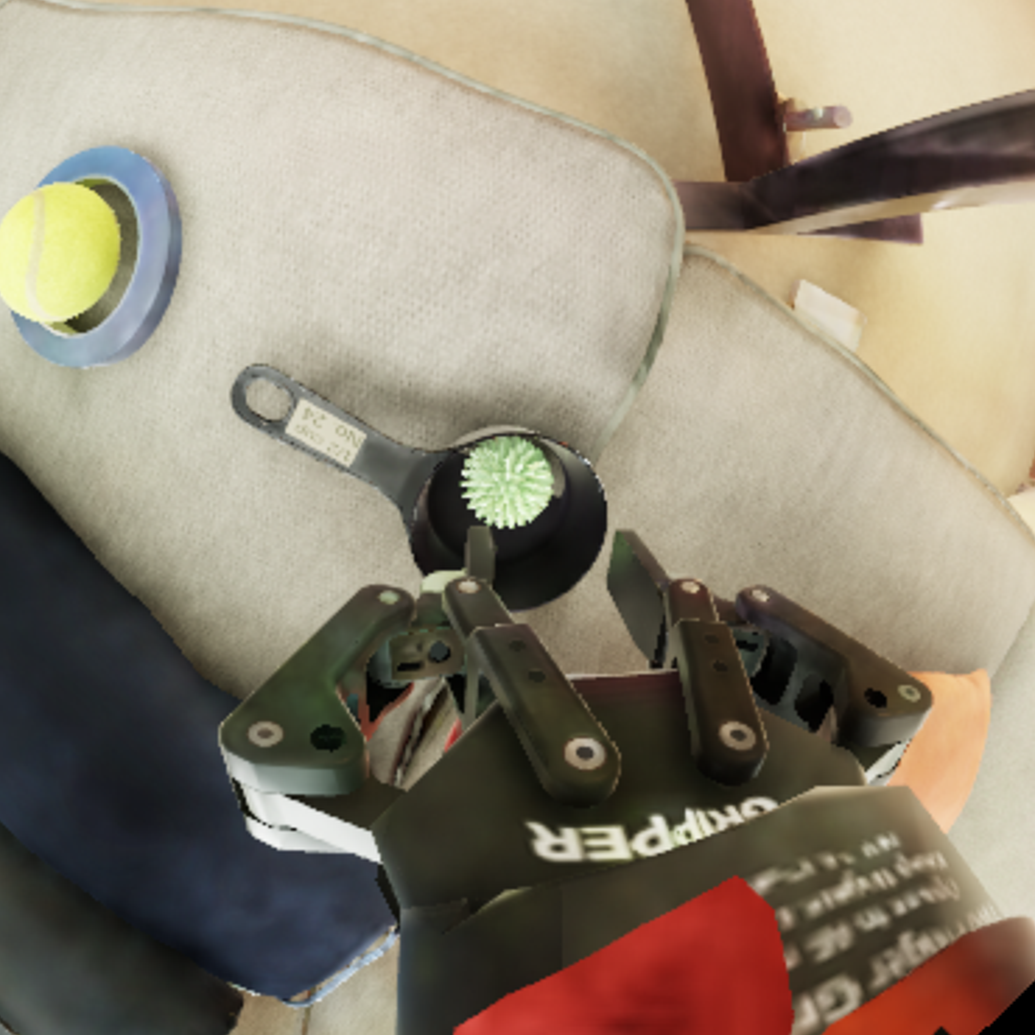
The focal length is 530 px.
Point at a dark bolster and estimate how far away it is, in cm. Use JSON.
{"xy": [4, 636], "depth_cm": 16.4}
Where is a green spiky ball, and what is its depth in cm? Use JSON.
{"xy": [513, 471], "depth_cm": 22.2}
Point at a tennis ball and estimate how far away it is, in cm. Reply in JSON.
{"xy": [62, 247], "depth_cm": 15.7}
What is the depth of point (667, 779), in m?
0.067
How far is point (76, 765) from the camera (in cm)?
16.2
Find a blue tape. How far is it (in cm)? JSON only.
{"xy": [130, 177], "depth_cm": 18.0}
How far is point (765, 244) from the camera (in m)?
0.624
